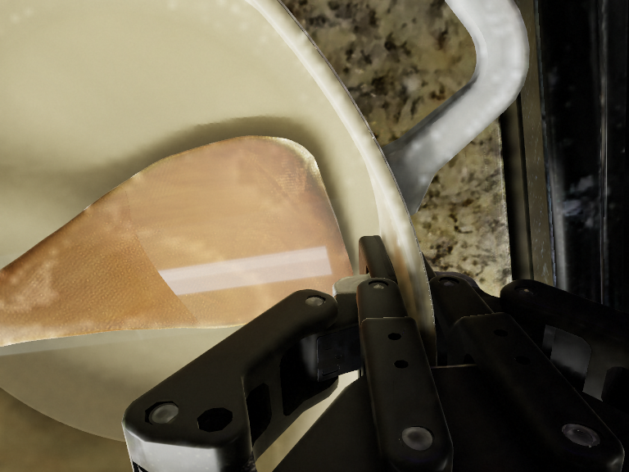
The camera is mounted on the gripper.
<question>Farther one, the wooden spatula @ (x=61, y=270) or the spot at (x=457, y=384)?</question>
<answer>wooden spatula @ (x=61, y=270)</answer>
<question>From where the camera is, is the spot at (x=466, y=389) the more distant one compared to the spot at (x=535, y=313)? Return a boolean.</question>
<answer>false</answer>
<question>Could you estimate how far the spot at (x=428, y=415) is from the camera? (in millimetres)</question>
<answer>75</answer>
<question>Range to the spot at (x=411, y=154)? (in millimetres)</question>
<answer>91</answer>
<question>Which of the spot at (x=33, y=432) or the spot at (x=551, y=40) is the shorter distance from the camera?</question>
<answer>spot at (x=551, y=40)</answer>
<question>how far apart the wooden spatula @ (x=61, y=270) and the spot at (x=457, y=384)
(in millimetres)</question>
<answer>157</answer>
